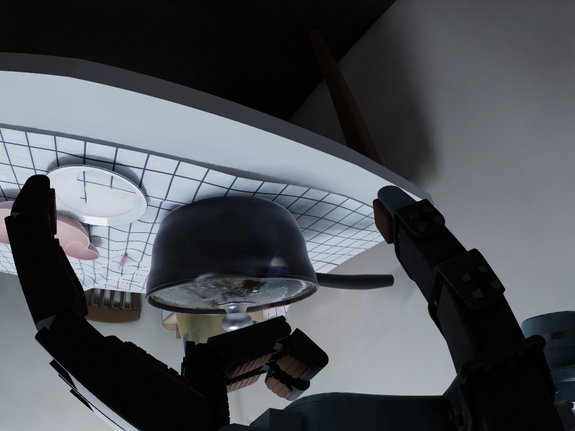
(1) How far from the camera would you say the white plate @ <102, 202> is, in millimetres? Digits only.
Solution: 346
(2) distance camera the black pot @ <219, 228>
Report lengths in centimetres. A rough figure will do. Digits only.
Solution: 34
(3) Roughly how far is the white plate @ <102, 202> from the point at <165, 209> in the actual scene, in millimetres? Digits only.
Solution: 96
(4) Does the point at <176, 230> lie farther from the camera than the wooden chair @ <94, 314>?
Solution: Nope.
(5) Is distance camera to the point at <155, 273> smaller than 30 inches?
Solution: Yep.
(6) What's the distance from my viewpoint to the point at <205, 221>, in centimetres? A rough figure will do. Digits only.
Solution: 34
